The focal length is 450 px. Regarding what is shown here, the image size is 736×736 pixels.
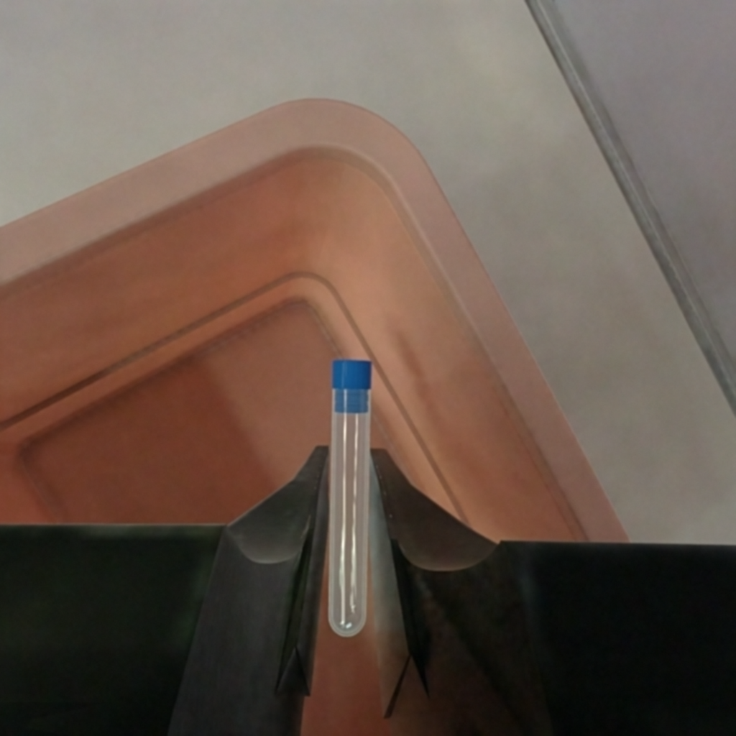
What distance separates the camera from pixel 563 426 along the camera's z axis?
12.0 centimetres

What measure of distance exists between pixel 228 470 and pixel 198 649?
0.224 metres

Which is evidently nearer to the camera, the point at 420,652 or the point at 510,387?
the point at 420,652

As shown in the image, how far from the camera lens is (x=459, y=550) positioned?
0.225 feet

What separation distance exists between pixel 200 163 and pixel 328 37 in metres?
0.209

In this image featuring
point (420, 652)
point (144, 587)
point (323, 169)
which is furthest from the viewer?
point (323, 169)

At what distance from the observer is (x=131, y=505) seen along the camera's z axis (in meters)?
0.232

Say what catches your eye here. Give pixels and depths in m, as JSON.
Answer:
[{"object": "clear test tube", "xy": [353, 596], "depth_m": 0.137}]

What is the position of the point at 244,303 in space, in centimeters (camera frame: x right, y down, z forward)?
(-5.6, -2.9, 20.4)

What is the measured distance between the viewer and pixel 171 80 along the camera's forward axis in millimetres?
242

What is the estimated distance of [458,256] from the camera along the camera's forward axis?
115mm

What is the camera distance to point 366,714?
253mm

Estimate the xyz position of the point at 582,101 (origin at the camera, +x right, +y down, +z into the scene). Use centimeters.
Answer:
(15.0, -18.6, 31.7)

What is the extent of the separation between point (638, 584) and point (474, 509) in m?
0.183

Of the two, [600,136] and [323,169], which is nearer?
[323,169]

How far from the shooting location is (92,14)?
0.236 m

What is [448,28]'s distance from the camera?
0.272 m

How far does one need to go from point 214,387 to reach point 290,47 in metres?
0.194
